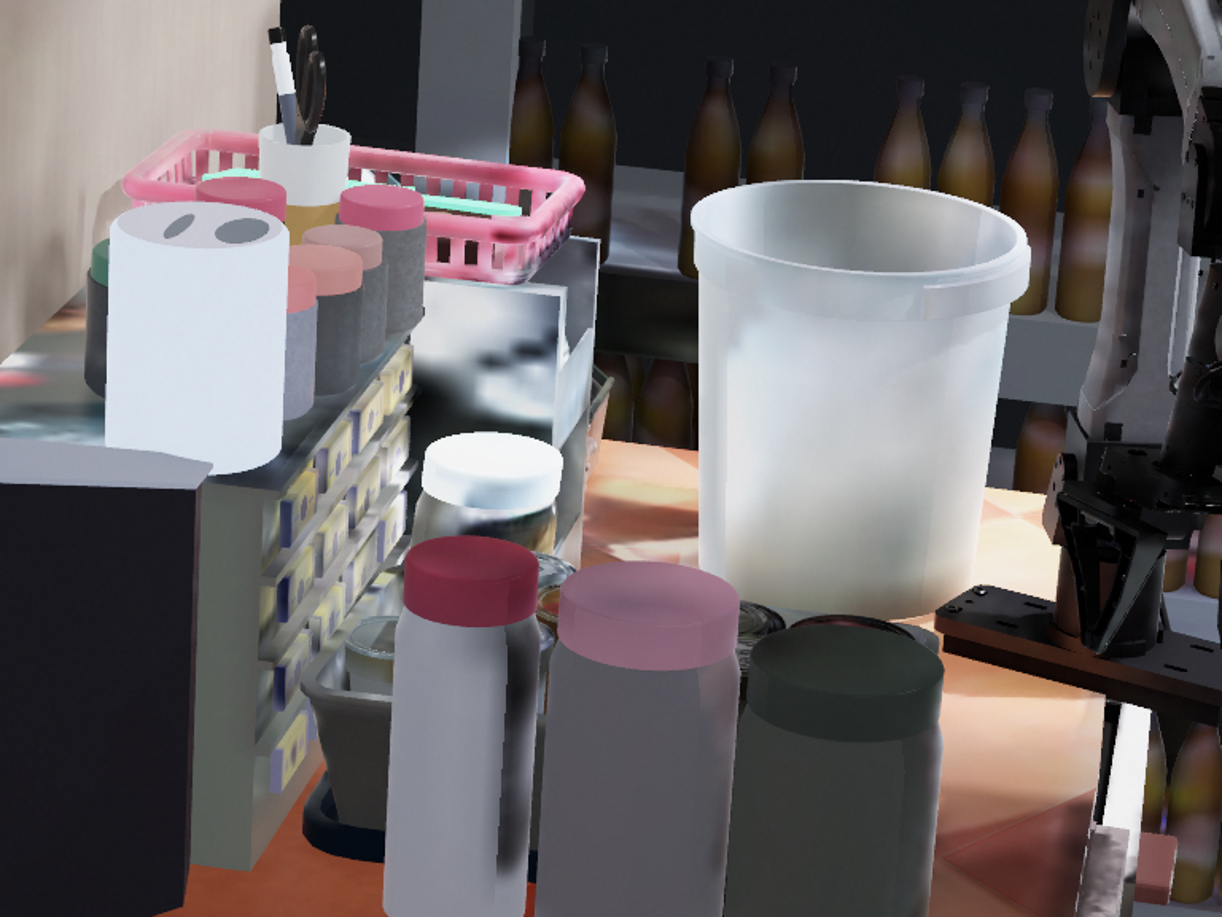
breadth of the white container near (186, 285): 0.09 m.
distance from the white container near (186, 285) to the jar near (665, 817): 0.36 m.
the white container near (186, 285) end-to-end length: 0.14 m.
deeper object, the white container near (186, 285) vs the large white container near (801, 354): The large white container.
the jar near (665, 817) or the pink basket near (516, 245) farther away: The pink basket.
